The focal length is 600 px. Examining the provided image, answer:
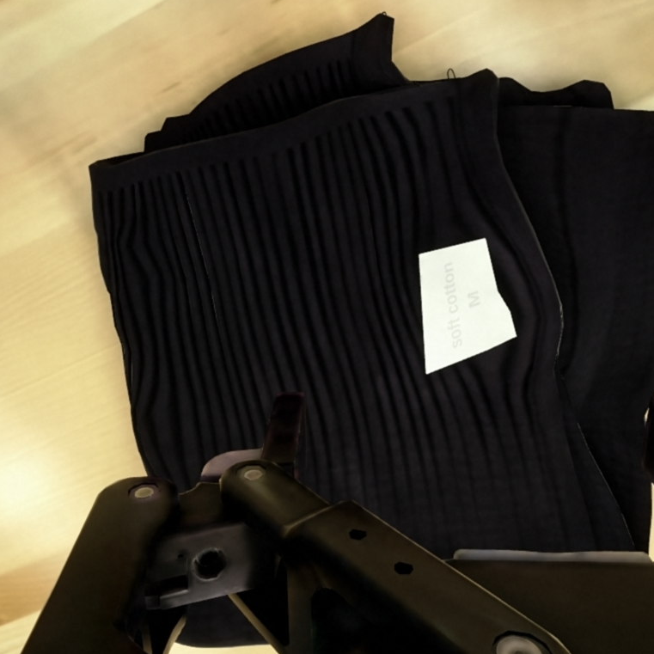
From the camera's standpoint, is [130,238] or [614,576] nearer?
[614,576]

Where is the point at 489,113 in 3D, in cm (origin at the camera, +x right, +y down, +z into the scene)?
(5.2, -6.8, 19.2)

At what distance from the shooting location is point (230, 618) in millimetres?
240

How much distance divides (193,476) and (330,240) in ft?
0.345

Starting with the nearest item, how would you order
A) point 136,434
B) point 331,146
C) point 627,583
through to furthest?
point 627,583, point 331,146, point 136,434

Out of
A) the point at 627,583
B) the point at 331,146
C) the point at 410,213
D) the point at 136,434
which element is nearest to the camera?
the point at 627,583

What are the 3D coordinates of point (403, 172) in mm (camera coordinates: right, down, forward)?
(26, -53, 205)

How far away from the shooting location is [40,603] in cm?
30.1

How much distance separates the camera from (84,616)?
0.257 feet

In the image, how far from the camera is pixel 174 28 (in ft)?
0.722

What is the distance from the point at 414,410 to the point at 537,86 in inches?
5.02

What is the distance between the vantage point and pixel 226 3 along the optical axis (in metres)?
0.217

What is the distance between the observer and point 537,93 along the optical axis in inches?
8.32

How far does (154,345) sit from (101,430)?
0.067 meters

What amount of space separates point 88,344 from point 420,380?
0.465 ft

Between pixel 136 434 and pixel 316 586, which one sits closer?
pixel 316 586

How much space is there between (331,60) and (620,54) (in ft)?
0.351

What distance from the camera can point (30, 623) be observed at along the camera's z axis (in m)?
0.305

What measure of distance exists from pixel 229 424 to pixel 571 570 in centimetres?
15.4

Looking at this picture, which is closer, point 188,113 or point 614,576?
point 614,576

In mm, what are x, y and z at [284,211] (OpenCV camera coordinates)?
(-14, -37, 196)

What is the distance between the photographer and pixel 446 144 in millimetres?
201

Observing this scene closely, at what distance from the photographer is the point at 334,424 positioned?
8.89 inches
